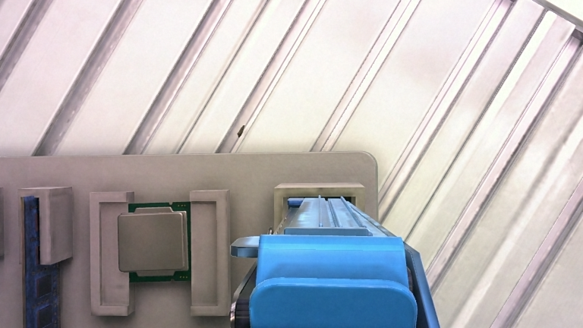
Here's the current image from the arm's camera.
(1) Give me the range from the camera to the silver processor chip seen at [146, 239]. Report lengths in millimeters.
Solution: Approximately 259 mm.
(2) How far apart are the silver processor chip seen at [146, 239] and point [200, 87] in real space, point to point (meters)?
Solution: Approximately 0.079 m.
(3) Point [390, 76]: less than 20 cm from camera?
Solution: No.
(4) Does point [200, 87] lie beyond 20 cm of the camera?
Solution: Yes.
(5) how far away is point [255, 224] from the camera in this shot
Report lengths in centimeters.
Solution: Approximately 26.9 cm.
